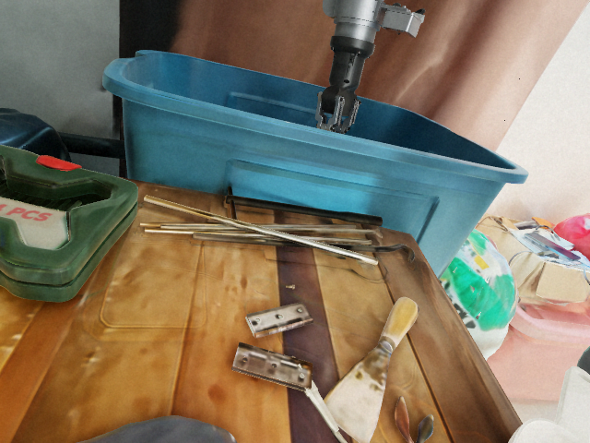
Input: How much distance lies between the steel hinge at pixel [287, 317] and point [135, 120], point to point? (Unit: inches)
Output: Around 12.1in.
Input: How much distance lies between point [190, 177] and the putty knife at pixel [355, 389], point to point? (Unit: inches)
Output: Around 13.1in.
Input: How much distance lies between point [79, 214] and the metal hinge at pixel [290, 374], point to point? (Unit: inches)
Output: Around 9.2in.
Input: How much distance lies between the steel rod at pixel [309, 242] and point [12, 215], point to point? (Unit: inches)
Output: Around 11.5in.
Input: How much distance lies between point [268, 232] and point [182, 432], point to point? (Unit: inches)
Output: Around 9.5in.
